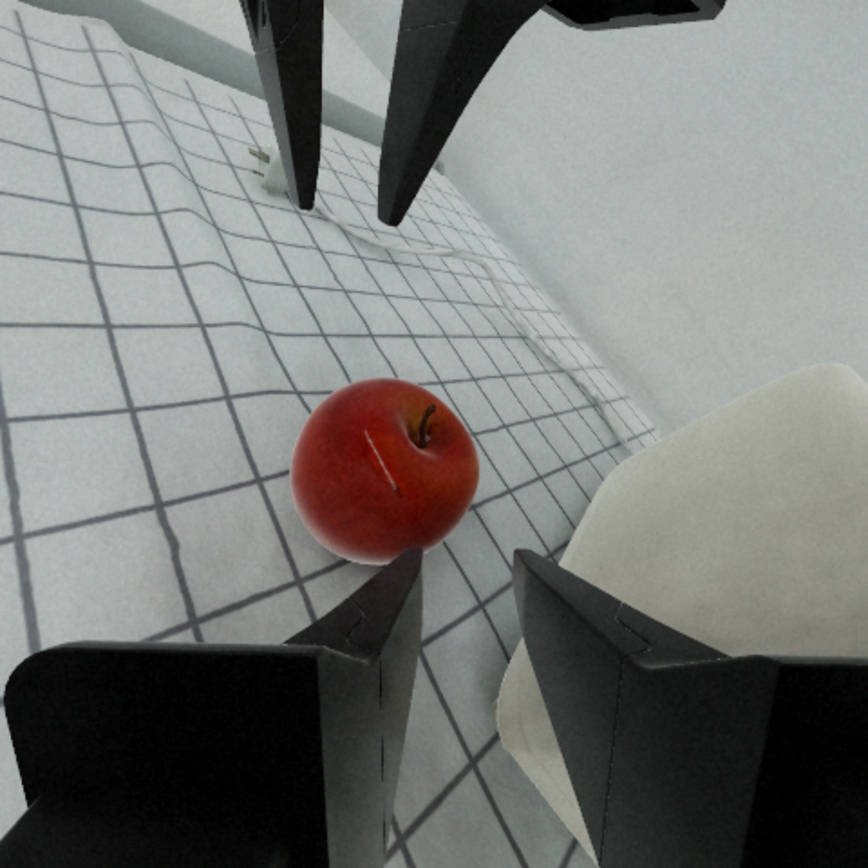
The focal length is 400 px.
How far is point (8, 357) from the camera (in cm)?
16.1
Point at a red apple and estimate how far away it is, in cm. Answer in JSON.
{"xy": [367, 433], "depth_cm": 14.0}
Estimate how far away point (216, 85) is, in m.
0.397
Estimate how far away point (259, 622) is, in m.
0.151
